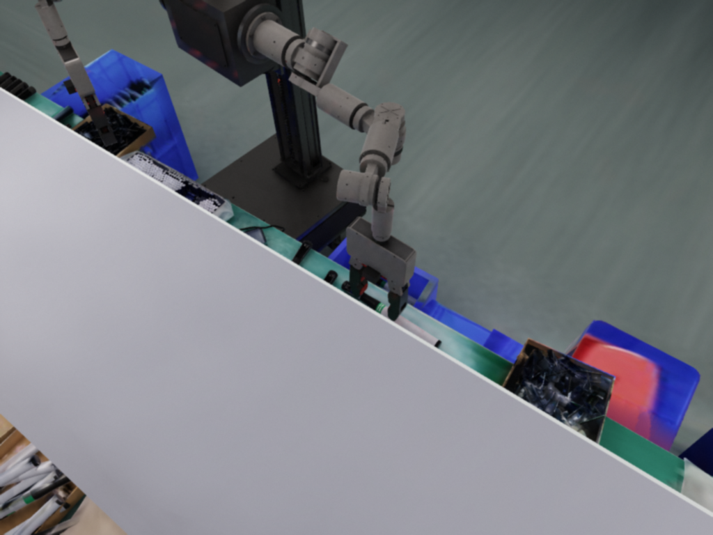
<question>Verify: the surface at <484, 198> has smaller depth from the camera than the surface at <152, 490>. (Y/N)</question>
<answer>N</answer>
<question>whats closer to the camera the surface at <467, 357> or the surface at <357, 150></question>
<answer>The surface at <467, 357> is nearer the lens.</answer>
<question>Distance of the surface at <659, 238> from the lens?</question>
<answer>The depth is 275 centimeters.</answer>
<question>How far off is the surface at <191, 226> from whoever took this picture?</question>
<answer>Roughly 114 centimeters.</answer>
